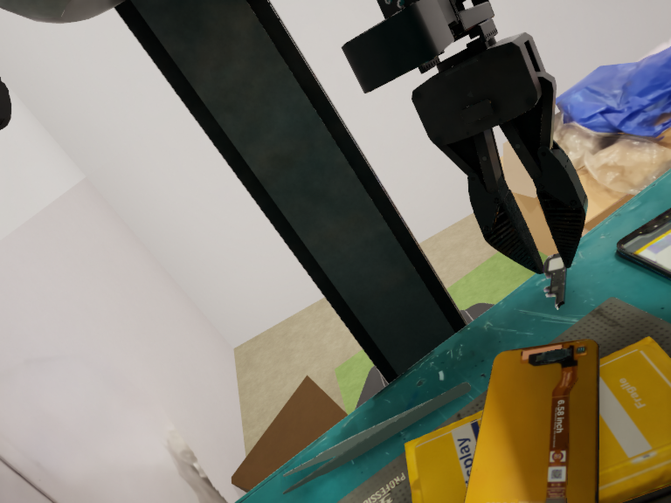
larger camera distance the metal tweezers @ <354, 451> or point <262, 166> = point <262, 166>
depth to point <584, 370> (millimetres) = 327
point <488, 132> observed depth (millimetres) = 394
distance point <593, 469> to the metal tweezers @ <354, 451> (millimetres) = 169
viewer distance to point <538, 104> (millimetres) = 363
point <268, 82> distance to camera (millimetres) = 608
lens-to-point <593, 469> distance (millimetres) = 273
